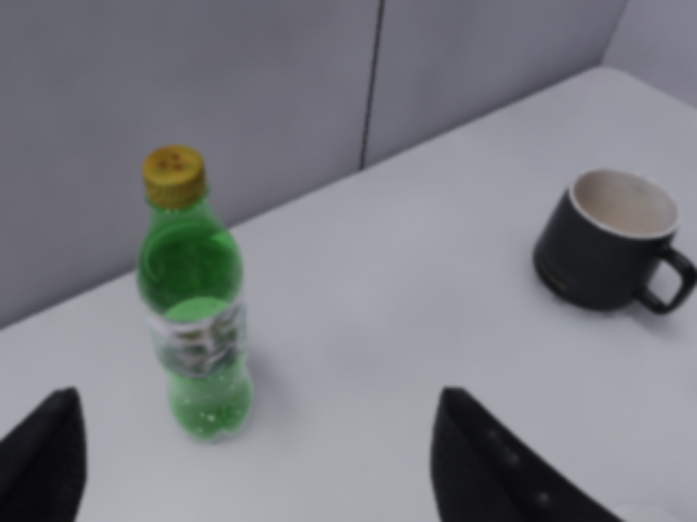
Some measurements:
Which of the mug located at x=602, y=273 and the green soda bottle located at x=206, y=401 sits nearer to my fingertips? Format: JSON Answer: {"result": "green soda bottle"}
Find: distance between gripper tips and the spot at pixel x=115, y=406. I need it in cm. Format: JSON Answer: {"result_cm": 37.1}
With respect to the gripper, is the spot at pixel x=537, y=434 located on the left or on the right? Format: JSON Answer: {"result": "right"}
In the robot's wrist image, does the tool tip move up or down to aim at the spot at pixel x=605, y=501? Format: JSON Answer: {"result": "down"}
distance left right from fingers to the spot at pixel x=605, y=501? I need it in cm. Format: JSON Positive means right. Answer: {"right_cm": 23.3}
